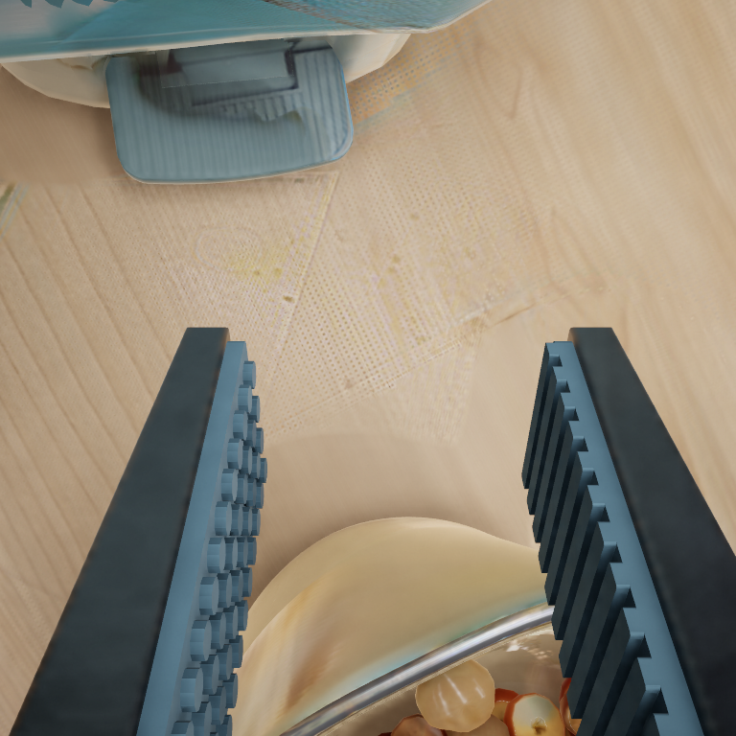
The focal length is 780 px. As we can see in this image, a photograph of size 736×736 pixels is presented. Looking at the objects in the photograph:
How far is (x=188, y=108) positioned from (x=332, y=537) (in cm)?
15.1

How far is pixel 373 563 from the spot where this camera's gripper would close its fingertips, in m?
0.143

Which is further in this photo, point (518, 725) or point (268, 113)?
point (268, 113)

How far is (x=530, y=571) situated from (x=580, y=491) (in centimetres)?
11.8

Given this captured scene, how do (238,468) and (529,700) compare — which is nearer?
(238,468)

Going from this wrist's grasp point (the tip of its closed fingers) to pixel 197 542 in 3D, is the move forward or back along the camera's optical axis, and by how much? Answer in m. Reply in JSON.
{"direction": "back", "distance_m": 0.028}

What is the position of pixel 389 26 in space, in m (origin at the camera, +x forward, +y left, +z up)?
(0.169, -0.005, 0.074)

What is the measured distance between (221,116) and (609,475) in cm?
20.8

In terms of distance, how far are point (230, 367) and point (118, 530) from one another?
0.078 ft

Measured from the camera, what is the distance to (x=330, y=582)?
0.743 ft

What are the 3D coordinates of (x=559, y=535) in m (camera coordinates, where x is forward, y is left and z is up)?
(0.081, -0.020, -0.017)

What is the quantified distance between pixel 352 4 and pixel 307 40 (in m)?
0.104

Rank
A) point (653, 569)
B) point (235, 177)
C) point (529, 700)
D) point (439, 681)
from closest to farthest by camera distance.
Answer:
point (653, 569) → point (439, 681) → point (529, 700) → point (235, 177)

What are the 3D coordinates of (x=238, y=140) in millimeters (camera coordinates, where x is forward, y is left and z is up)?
(246, 41, 72)

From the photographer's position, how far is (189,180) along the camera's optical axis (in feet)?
0.797

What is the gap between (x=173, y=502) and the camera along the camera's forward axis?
0.068 meters

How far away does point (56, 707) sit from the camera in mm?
54

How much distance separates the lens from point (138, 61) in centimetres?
24.4

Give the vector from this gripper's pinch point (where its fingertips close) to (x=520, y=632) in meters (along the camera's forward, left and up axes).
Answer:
(0.067, -0.028, -0.049)

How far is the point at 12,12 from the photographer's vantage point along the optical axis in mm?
143

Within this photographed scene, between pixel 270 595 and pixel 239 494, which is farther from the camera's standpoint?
pixel 270 595

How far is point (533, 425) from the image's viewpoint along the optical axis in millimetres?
94

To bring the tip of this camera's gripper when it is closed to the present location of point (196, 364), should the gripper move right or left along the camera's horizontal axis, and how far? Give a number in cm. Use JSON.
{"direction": "left", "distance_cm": 2.2}

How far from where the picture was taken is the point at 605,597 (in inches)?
2.58

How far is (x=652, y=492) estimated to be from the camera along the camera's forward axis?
0.069 metres

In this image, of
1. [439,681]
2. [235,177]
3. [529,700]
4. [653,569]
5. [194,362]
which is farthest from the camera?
[235,177]

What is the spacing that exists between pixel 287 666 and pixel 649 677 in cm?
14.1
